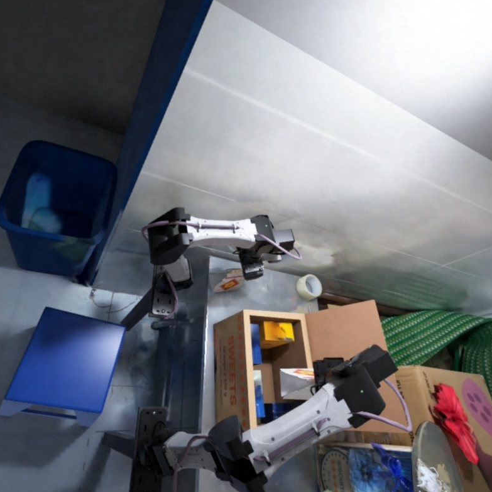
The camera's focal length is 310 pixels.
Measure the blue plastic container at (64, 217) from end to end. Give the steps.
Physical size ≈ 58.8 cm
Endpoints: (35, 272), (72, 148)
Size in pixels = √((72 − 35)² + (272 − 148)²) = 129 px
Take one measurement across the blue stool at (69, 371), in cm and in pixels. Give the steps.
Physical size ≈ 26.8 cm
Endpoints: (22, 358), (110, 384)
Size in pixels = √((110 − 22)² + (384 − 358)²) = 92 px
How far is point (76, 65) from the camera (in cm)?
166.6
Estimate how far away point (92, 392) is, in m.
0.968
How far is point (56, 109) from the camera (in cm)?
190.6
